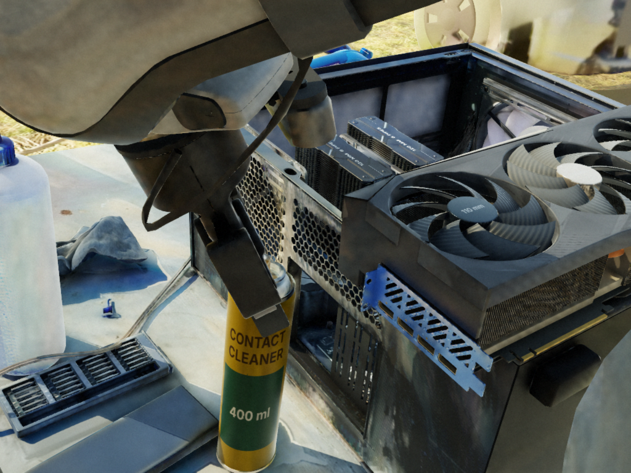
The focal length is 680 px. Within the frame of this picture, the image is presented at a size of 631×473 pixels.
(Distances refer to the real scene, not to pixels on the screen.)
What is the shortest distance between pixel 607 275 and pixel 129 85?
0.375m

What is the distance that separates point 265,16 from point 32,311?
0.517m

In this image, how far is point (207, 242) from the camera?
0.462m

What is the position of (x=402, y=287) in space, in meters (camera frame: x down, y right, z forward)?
(0.031, 0.054, 0.423)

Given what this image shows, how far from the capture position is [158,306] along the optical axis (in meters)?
0.794

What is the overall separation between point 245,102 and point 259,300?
0.452 ft

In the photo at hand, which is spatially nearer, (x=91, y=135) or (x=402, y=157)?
(x=91, y=135)

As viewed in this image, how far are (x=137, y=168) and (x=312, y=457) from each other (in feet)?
1.132

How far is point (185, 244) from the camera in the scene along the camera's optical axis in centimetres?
90.7

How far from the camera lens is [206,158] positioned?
0.417m

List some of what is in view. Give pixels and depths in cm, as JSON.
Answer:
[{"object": "grey bit tray", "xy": [58, 398], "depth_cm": 64.9}, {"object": "grey rag", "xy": [113, 228], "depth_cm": 83.8}, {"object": "graphics card", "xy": [570, 235], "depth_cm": 41.8}, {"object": "cord", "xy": [58, 356], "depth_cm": 64.7}]

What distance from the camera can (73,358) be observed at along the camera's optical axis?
2.249ft

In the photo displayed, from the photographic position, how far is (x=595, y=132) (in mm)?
575

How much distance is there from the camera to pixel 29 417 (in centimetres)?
62.6

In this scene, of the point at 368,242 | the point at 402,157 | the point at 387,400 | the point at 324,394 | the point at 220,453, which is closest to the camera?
the point at 368,242

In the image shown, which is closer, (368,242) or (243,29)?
(243,29)

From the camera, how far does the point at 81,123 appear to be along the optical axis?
0.254 m

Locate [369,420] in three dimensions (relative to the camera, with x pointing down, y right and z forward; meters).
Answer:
(0.162, 0.047, 0.601)
